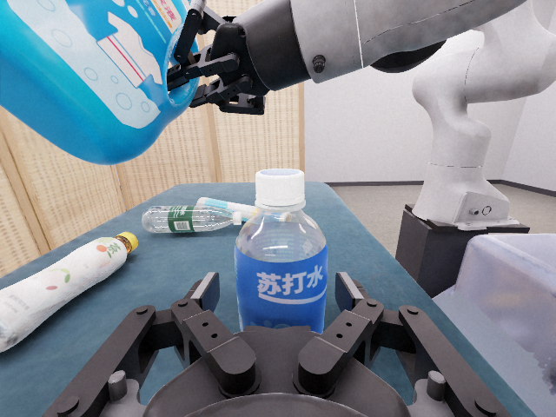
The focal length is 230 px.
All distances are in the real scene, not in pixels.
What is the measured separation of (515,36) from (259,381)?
0.667 metres

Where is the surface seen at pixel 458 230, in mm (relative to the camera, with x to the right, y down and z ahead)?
(428, 53, 537)

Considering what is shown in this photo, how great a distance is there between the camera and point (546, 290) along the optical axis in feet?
1.078

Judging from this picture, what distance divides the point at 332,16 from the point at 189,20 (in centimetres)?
12.6

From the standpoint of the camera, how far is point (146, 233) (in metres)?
0.556

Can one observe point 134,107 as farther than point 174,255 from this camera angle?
No

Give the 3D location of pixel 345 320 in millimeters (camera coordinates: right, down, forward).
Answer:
(30, 49, 100)

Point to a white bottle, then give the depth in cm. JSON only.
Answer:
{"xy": [36, 302], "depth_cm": 27.3}

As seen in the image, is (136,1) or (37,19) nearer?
(37,19)

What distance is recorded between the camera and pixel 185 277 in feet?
1.262

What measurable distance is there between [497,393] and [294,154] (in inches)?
45.96

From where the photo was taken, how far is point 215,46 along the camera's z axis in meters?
0.224

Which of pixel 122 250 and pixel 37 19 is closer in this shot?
pixel 37 19

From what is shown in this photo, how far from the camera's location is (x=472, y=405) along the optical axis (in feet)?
0.224

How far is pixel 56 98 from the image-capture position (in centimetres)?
14.6

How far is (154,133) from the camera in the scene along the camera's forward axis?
0.706 ft

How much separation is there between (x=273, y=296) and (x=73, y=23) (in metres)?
0.228

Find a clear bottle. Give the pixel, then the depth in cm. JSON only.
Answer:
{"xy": [172, 221], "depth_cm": 51.9}

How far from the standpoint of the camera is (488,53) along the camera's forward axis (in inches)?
17.43
